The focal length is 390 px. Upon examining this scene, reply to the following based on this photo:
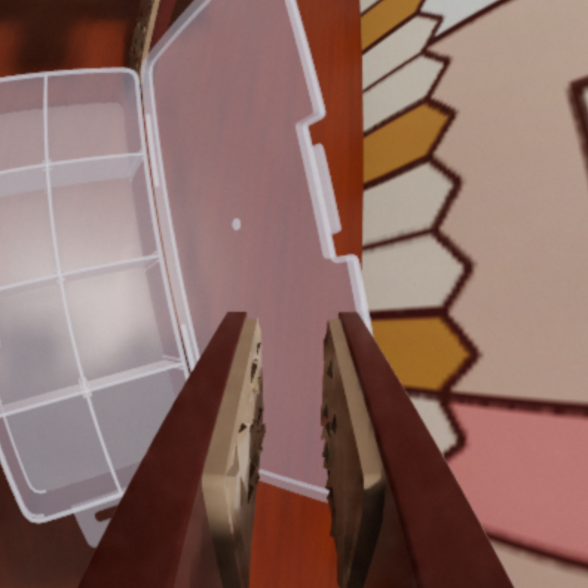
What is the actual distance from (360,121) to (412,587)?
0.217m

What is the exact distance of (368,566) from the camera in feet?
0.108

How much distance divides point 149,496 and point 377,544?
21mm

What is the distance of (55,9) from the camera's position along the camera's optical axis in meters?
0.113

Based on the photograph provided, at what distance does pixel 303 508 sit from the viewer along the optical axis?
159 millimetres

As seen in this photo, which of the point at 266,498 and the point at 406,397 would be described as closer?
the point at 406,397

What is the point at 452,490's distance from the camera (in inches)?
1.06

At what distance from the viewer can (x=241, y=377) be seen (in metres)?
0.047

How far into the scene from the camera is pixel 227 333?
0.190 feet

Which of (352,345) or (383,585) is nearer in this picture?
(383,585)

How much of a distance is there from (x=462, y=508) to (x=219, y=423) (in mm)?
24

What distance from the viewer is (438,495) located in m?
0.027

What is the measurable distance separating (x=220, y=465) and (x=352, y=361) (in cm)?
2.5

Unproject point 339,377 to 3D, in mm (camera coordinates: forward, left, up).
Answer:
(48, -6, -11)

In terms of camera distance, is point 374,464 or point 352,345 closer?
point 374,464

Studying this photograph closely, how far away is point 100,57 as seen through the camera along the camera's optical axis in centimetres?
12.5

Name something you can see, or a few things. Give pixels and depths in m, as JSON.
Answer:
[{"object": "clear plastic sorting box", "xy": [101, 367], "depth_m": 0.119}]

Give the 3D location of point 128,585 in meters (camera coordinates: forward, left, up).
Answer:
(0.018, 0.011, -0.018)
